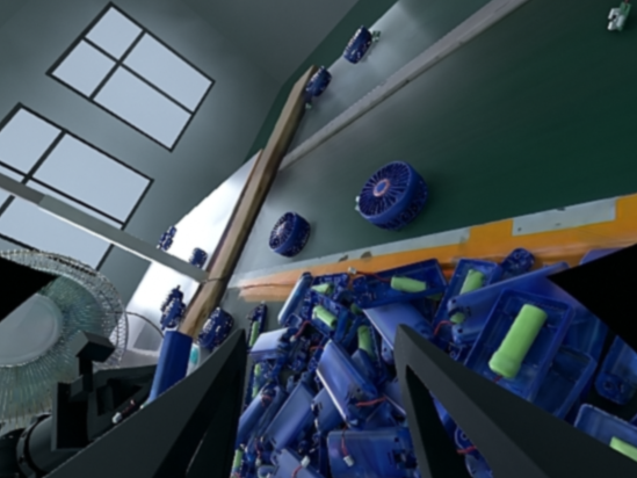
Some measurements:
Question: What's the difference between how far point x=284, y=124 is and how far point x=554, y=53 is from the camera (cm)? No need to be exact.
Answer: 69 cm

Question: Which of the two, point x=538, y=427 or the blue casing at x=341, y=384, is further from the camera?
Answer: The blue casing at x=341, y=384

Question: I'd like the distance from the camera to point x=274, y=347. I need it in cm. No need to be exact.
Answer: 43 cm

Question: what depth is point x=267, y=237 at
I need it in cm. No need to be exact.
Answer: 82 cm

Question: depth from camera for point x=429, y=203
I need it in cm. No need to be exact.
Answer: 42 cm

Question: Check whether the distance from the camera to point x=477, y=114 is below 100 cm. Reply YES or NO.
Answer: YES

